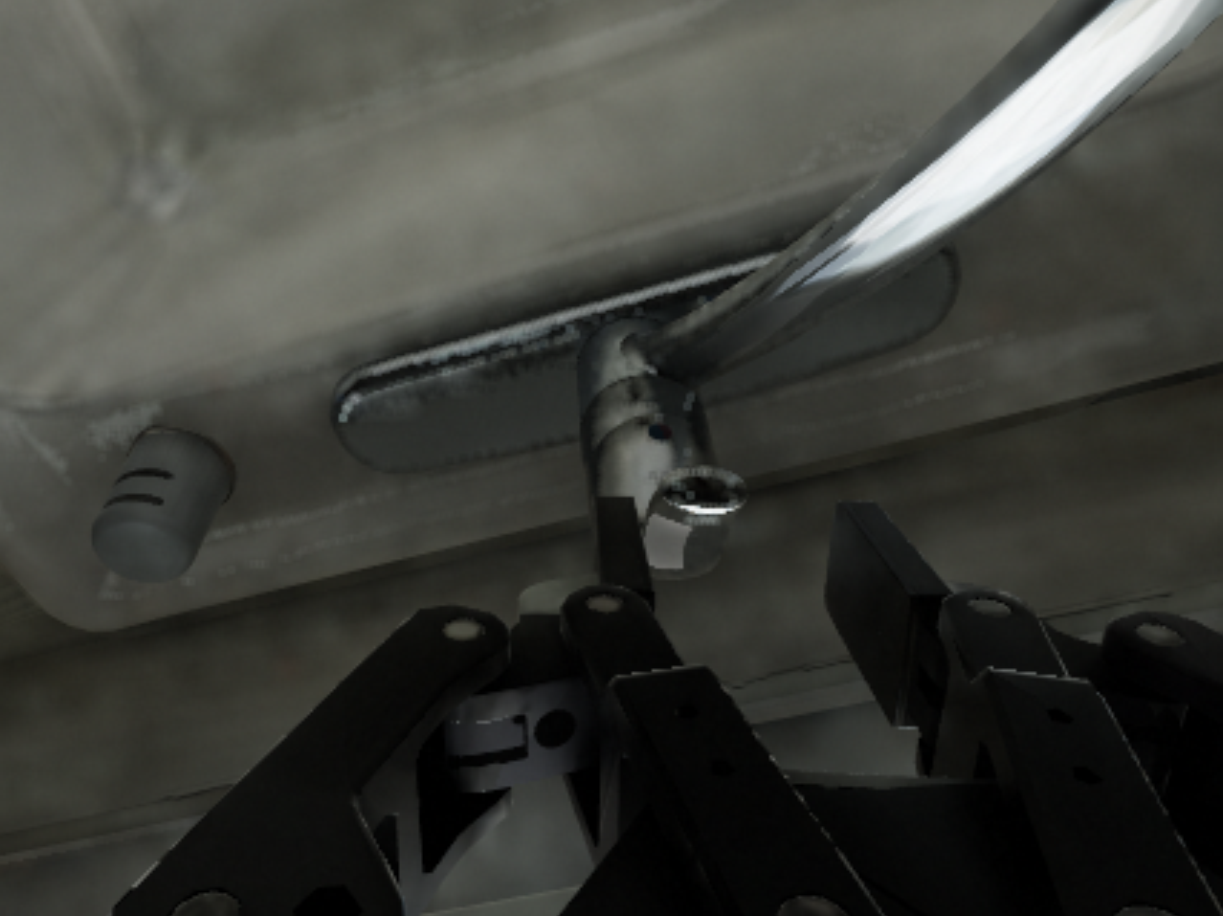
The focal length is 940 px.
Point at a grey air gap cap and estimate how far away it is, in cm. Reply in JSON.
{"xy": [136, 541], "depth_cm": 36.4}
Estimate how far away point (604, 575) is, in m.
0.135
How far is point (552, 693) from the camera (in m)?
0.117
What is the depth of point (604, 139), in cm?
42.7
